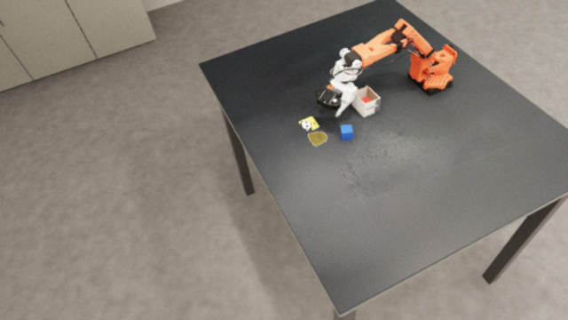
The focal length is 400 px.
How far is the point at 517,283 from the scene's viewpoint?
4.945 ft

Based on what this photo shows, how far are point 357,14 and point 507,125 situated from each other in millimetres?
654

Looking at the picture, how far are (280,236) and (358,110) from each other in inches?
31.16

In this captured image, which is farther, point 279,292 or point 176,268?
point 176,268

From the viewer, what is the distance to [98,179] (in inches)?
78.81

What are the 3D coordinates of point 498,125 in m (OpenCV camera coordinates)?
(0.562, -0.090, 1.044)

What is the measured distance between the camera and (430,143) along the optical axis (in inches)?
40.43

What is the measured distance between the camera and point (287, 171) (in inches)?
39.82

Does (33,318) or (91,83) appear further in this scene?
(91,83)

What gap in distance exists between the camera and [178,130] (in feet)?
7.11

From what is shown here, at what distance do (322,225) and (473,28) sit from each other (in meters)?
2.17

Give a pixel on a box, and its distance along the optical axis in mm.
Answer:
[358, 104], 1103 mm

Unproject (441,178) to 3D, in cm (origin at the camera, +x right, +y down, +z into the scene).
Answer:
(37.9, 4.4, 95.8)

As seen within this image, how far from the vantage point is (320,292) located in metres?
1.55

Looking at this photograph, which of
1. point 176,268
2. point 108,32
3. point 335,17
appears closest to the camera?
point 335,17

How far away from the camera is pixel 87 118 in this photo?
228.8cm

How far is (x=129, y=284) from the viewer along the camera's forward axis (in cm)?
164.0

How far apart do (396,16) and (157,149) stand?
1.34 m
